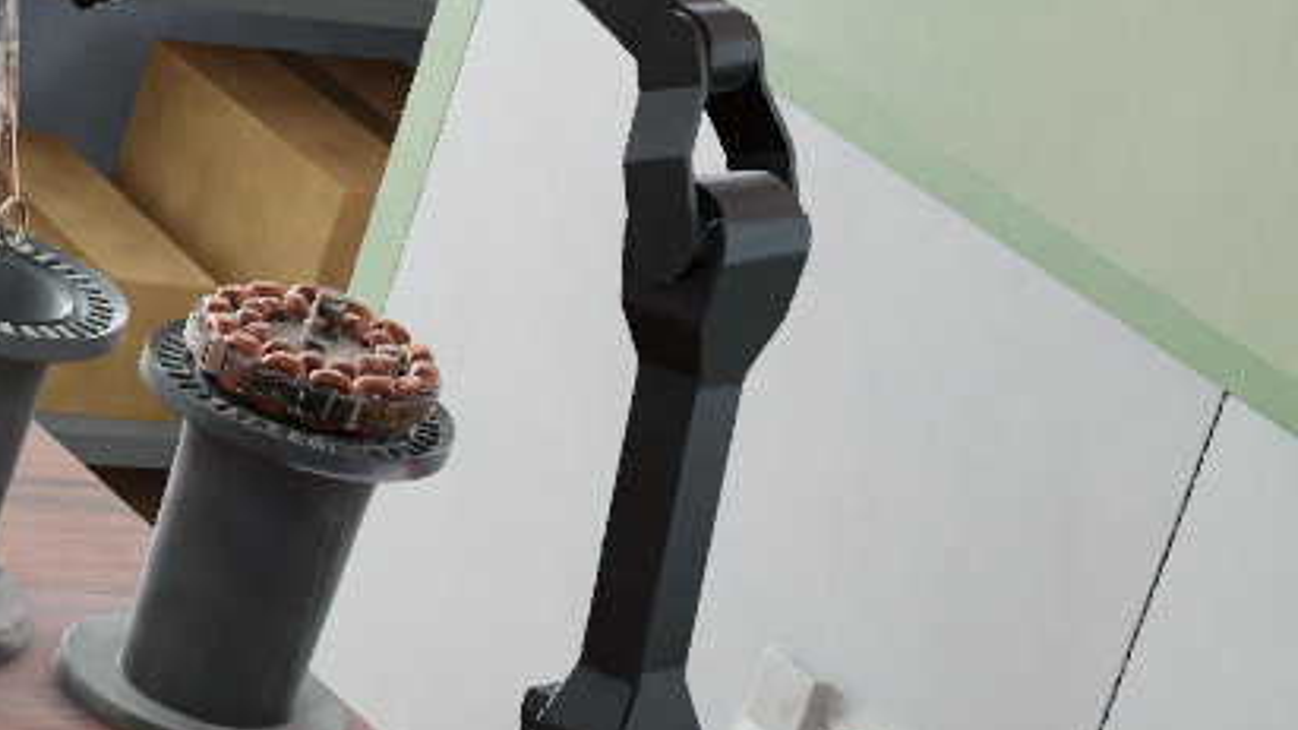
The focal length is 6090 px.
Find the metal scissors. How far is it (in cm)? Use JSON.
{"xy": [4, 58], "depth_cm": 294.0}
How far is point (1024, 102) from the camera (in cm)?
338.6
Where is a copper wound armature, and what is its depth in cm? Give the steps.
Location: (367, 390)
Opposite edges: (202, 300), (427, 420)
Size in pixels = sqrt((427 - 202)^2 + (420 - 300)^2) = 255 px
Actual size: about 12.4 cm
Distance = focal length * actual size / size in pixels = 6090 * 12.4 / 255 = 296.1 cm
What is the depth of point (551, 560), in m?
3.515
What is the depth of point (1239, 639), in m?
3.075
